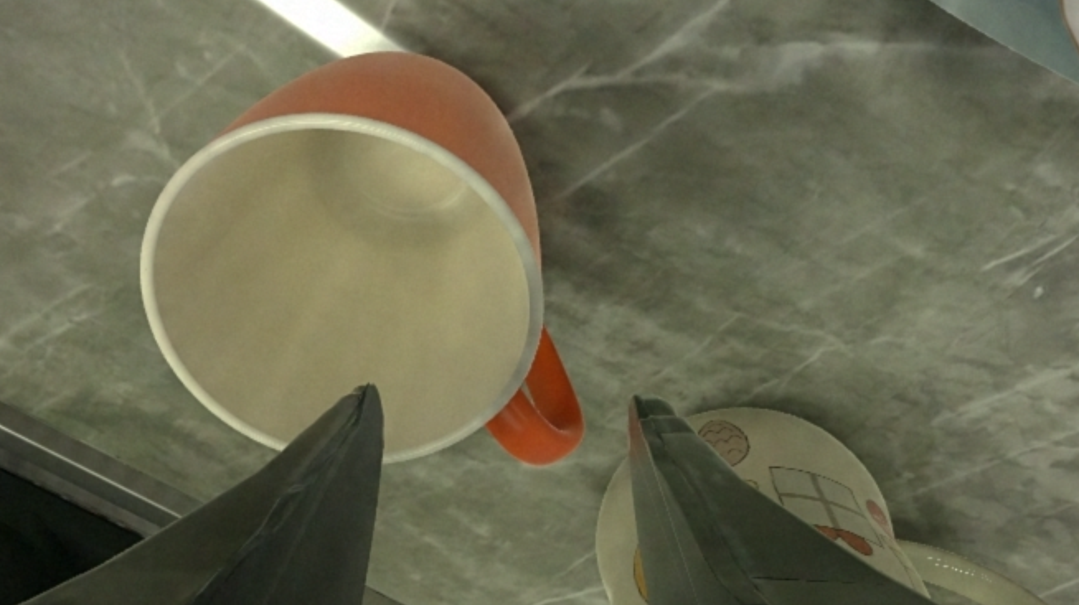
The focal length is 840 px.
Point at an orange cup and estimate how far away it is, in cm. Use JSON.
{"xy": [314, 259], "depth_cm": 24.3}
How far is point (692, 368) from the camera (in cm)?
29.9
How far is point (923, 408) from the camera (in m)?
0.304
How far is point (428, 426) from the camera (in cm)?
19.3
